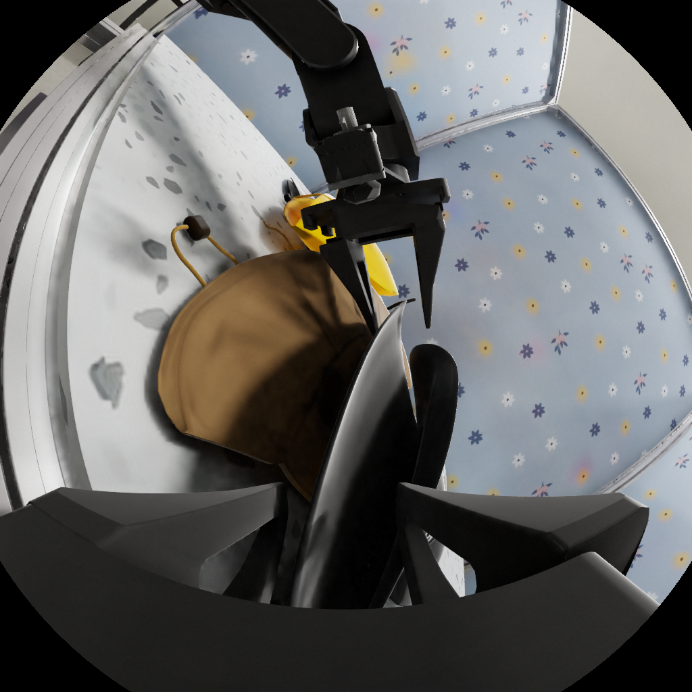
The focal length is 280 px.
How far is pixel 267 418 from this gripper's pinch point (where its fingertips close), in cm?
5.7

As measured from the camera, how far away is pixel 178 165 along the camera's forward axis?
15.9 centimetres

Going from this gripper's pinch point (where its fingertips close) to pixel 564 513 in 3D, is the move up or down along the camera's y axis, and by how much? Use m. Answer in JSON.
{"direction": "up", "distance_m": 0.033}

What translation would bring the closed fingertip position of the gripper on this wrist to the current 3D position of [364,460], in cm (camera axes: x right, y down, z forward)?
(1.0, 0.1, 3.9)

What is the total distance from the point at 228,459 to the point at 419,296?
2.224ft

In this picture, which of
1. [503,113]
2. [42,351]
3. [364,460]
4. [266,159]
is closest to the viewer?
[42,351]

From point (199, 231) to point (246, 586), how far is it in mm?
174

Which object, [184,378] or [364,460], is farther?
[364,460]

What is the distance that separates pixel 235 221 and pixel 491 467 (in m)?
0.75

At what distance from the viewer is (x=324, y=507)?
8.5 centimetres

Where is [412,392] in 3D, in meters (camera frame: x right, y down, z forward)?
(0.169, 0.117, 0.692)

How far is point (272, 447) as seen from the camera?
12.5 centimetres

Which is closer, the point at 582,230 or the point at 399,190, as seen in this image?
the point at 399,190

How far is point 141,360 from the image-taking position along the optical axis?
0.300ft

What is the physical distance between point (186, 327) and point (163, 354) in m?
0.02

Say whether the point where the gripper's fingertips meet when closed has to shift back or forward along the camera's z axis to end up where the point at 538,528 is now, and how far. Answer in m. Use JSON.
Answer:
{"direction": "back", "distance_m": 0.067}

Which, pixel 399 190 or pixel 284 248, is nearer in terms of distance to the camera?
pixel 399 190

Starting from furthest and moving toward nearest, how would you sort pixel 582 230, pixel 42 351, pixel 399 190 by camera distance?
1. pixel 582 230
2. pixel 399 190
3. pixel 42 351

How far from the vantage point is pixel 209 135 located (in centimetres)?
23.4

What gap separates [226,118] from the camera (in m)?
0.32

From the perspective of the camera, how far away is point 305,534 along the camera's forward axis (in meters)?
0.07

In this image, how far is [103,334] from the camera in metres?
0.08

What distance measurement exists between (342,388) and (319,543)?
121mm

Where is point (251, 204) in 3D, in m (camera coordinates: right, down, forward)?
(-0.105, -0.157, 0.272)

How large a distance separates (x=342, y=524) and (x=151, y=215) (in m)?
0.19

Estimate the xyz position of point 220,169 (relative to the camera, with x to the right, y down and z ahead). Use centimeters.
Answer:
(-12.9, -18.2, 23.0)

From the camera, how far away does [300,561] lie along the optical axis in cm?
6.1
